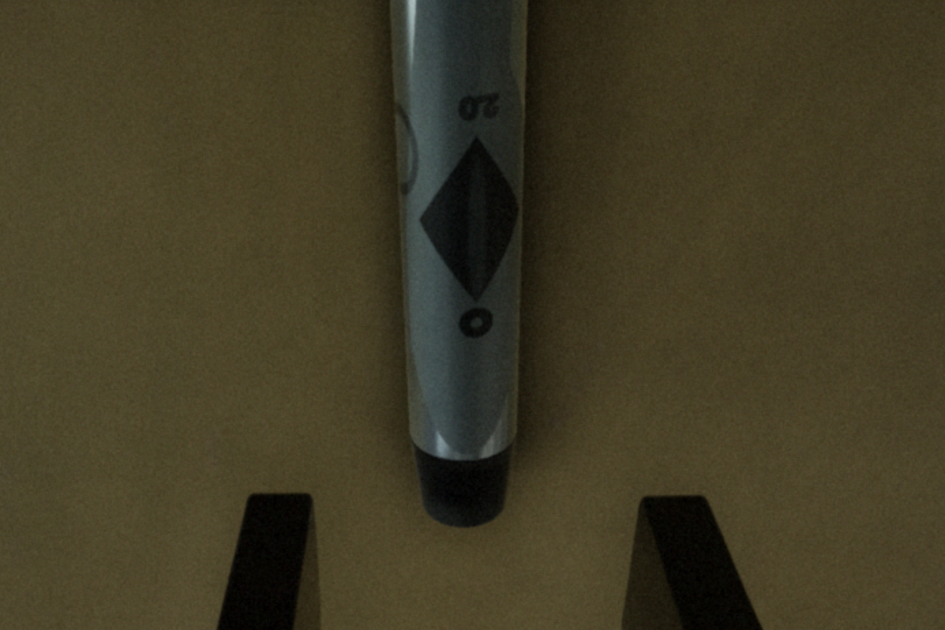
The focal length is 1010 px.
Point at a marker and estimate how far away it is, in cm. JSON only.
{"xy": [467, 41], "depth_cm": 10.7}
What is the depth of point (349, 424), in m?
0.15
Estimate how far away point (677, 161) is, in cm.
13.0
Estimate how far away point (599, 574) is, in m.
0.17
